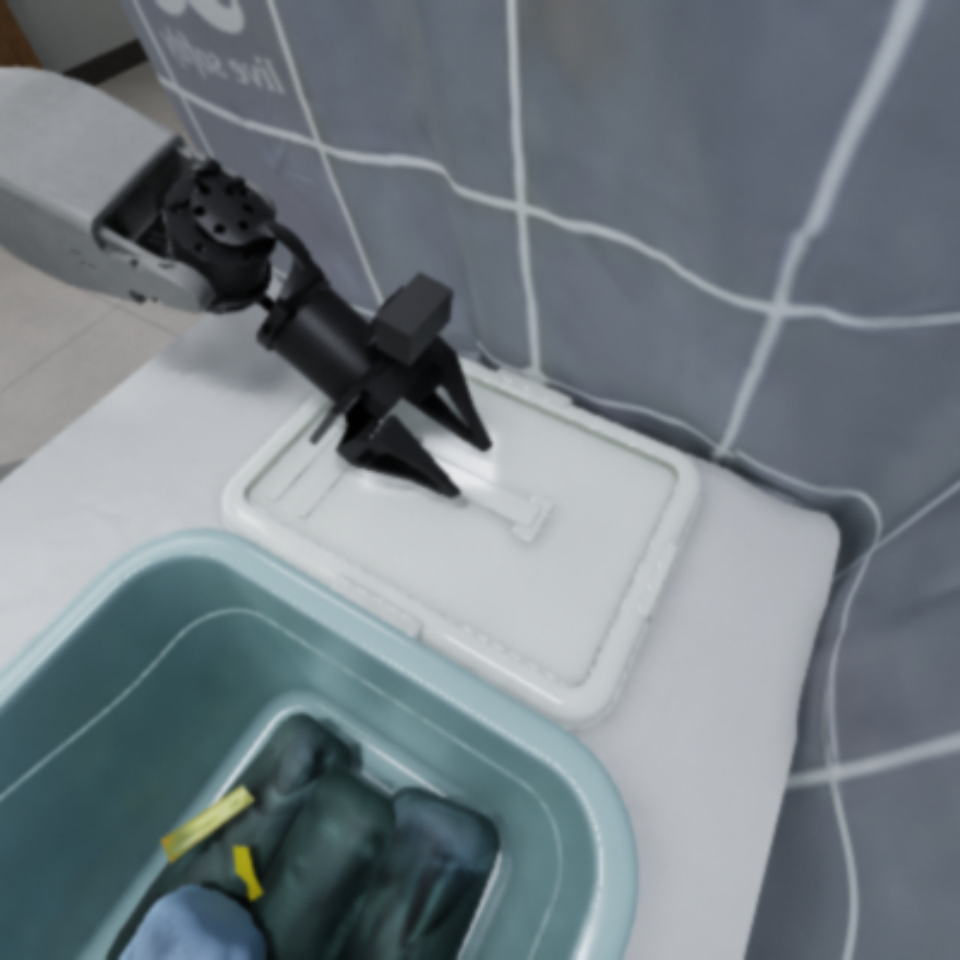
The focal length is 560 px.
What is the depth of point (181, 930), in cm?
22.5
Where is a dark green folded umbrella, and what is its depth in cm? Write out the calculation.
Position in the image: (430, 918)
Opposite edges: (377, 872), (479, 904)
Size in pixels = √((479 - 377)² + (904 - 872)²) = 107 px
Actual size ≈ 5.3 cm
Distance from the camera = focal length × actual size / size in pixels = 560 × 5.3 / 107 = 27.7 cm
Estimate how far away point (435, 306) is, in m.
0.298
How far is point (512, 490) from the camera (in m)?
0.428
